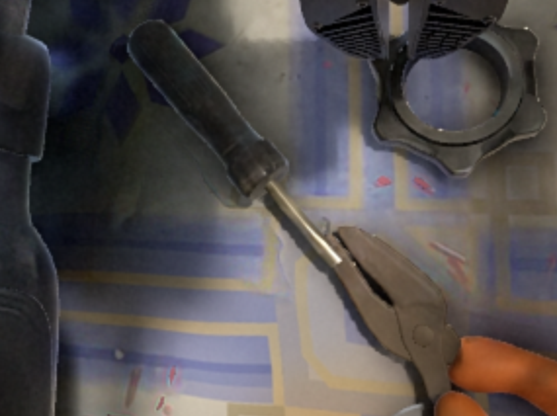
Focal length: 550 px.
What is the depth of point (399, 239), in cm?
22.4
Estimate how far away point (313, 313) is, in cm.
22.8
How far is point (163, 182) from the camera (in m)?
0.253
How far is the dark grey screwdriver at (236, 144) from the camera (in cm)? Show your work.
Physical span ≈ 13.2 cm
Endpoints: (137, 25), (335, 263)
Span in pixels = √((335 − 137)² + (263 − 25)²) = 310 px
Depth = focal length × physical span / span in pixels = 550 × 13.2 / 310 = 23.4 cm
